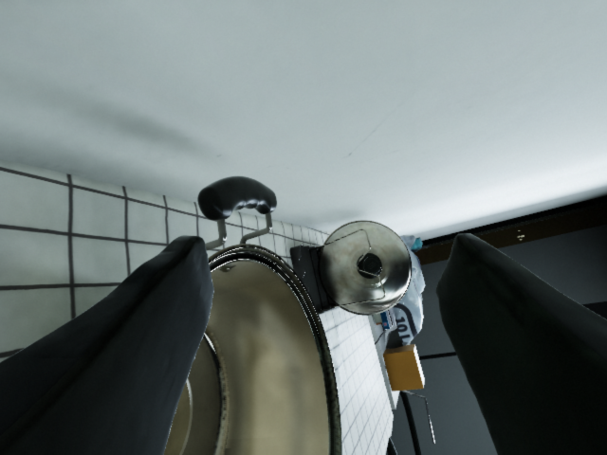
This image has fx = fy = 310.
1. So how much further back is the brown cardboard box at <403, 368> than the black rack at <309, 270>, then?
About 39.0 cm further away.
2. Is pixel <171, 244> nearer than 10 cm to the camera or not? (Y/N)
Y
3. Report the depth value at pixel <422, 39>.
That's 18.6 cm.
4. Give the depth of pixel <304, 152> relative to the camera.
30.9 cm, roughly.
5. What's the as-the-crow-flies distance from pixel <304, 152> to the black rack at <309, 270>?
I'd say 39.3 cm.
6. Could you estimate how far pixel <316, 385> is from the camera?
Looks like 30.2 cm.
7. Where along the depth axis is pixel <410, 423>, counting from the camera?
Roughly 154.9 cm.
